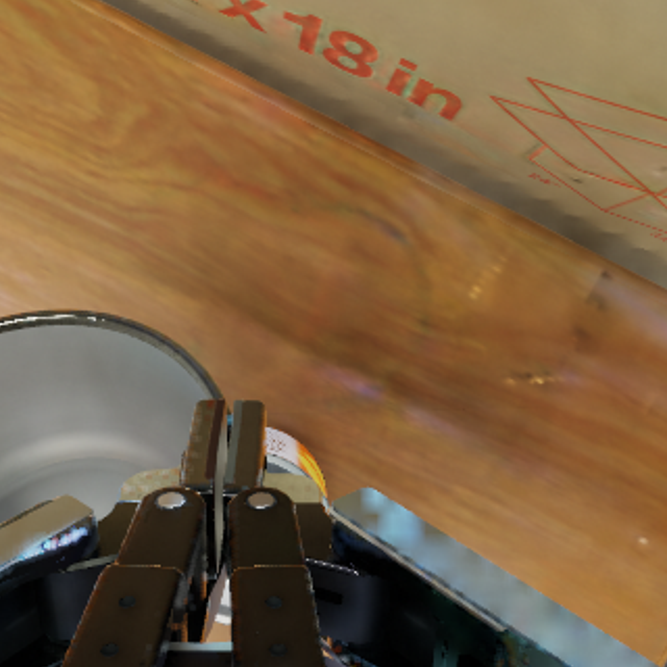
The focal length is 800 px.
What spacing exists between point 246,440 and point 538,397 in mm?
216

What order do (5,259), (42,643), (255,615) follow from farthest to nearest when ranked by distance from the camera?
(5,259) → (42,643) → (255,615)

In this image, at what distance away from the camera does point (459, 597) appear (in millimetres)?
119

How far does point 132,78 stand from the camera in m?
0.332

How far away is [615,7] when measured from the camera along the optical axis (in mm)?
245

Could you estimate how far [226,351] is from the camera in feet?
1.120

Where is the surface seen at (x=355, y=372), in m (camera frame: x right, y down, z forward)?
(0.009, 0.017, 0.345)

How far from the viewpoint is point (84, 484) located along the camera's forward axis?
236mm

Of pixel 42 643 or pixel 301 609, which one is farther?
pixel 42 643

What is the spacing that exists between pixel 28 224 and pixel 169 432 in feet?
0.502

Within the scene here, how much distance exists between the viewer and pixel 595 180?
1.159 ft

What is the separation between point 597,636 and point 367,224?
0.247m

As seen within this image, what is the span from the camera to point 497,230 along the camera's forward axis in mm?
346

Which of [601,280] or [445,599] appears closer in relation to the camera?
[445,599]

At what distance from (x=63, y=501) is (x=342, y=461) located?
0.219 metres

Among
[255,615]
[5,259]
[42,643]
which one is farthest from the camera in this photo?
[5,259]

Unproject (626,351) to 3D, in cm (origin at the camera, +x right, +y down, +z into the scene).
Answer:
(12.4, 0.8, 35.2)

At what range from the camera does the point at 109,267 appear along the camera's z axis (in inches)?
13.23

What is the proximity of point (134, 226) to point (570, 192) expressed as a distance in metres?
0.201

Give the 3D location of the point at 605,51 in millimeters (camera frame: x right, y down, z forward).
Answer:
(88, -92, 267)

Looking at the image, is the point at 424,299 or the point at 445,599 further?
the point at 424,299

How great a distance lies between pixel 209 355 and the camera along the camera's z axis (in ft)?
1.119
